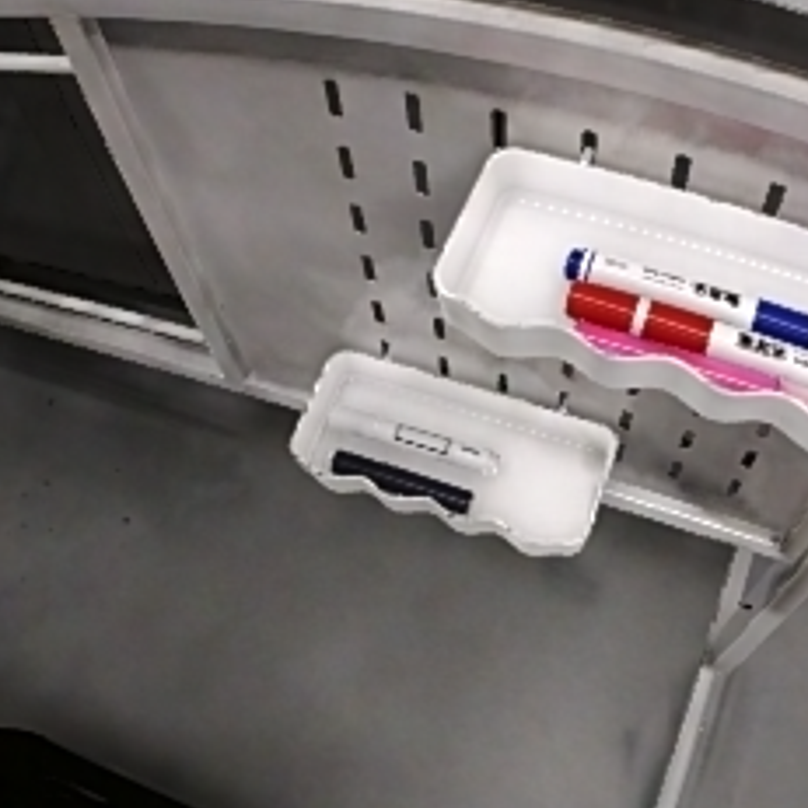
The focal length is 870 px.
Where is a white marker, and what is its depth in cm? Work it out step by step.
Position in the image: (348, 414)
Endpoints: (329, 414), (499, 465)
Size in pixels = sqrt((499 - 329)^2 + (465 - 414)^2) = 177 px
Actual size: about 11.7 cm
Depth = focal length * actual size / size in pixels = 870 * 11.7 / 177 = 57.5 cm
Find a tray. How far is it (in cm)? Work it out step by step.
Position in the image: (554, 487)
Endpoints: (311, 398), (601, 492)
Size in pixels = sqrt((601 - 311)^2 + (492 - 398)^2) = 305 px
Actual size: about 20.0 cm
Depth = focal length * actual size / size in pixels = 870 * 20.0 / 305 = 57.0 cm
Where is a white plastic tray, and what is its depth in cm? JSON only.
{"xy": [473, 271], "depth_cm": 36.2}
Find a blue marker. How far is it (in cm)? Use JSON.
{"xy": [592, 264], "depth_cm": 34.4}
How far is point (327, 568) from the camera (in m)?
0.996
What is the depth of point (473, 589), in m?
0.989
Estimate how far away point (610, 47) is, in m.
0.279
